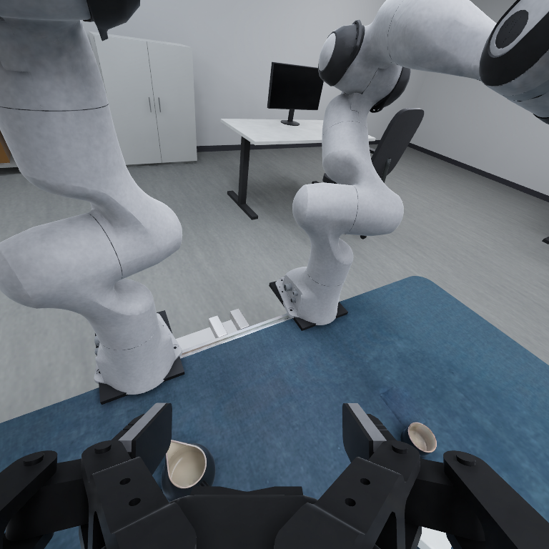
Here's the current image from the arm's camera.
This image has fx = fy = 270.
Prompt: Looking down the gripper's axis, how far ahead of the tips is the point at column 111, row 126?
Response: 169 mm

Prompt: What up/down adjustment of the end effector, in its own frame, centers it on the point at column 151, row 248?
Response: up 131 mm

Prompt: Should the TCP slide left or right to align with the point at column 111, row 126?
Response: left

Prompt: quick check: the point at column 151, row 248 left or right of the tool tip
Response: left

